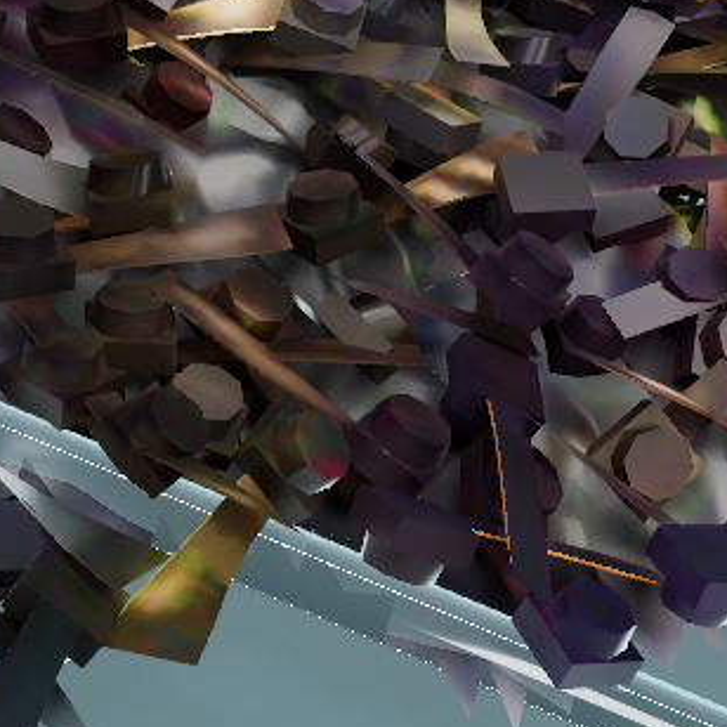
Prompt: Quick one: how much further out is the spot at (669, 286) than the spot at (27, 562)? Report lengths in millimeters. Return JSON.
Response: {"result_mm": 35}

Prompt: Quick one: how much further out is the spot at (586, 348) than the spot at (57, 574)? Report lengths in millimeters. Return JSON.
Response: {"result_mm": 34}

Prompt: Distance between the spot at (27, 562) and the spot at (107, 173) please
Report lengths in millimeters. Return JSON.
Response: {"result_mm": 38}

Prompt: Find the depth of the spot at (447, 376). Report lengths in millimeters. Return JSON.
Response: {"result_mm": 180}

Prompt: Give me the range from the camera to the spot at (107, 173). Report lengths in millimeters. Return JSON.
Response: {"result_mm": 170}

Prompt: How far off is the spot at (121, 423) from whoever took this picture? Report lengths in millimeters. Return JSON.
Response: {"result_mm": 159}

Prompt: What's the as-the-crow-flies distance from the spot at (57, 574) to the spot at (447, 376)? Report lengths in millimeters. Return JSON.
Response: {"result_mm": 47}

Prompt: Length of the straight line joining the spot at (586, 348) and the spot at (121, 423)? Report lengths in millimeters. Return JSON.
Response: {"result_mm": 44}

